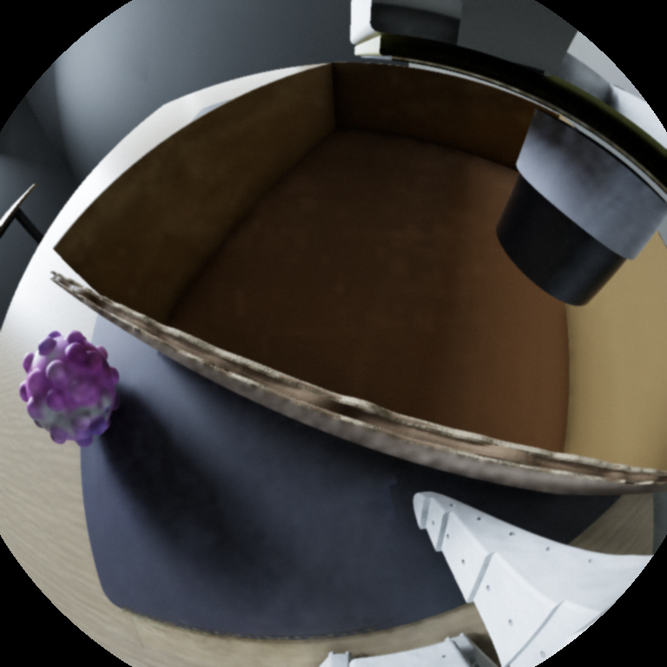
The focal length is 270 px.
Query: Estimate the distance between the camera and the spot at pixel [375, 260].
A: 28.9 cm
B: 15.0 cm
Result: B: 15.0 cm
Query: The spot at pixel [134, 265] — depth?
A: 5.8 cm
B: 10.5 cm
Result: B: 10.5 cm
Query: Any idea how far the spot at pixel [388, 499] is from the spot at pixel [444, 346]?
A: 4.4 cm
B: 13.2 cm
C: 2.6 cm
D: 7.6 cm
Result: D: 7.6 cm
Query: camera to the spot at pixel [444, 346] distance pls
A: 4.2 cm
B: 21.3 cm
C: 7.2 cm
D: 12.4 cm
Result: D: 12.4 cm
Query: Which one is less deep in the scene, the spot at pixel [468, 430] or the spot at pixel [364, 180]?
A: the spot at pixel [468, 430]
B: the spot at pixel [364, 180]
Result: A: the spot at pixel [468, 430]
Query: Estimate how far from the lens the spot at pixel [247, 457] is.
A: 7.0 cm
B: 11.0 cm
Result: B: 11.0 cm
